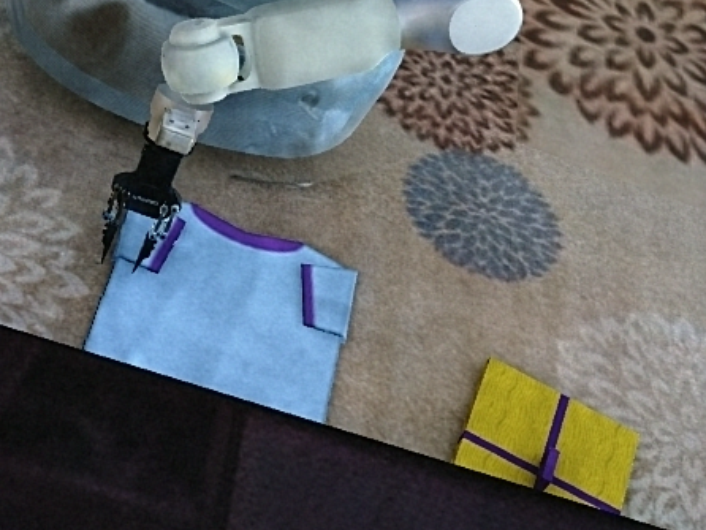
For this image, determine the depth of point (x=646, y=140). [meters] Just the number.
2.94
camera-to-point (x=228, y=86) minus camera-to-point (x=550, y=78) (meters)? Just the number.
-0.75
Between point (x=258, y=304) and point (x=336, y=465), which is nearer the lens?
point (x=336, y=465)
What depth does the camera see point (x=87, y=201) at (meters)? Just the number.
2.40
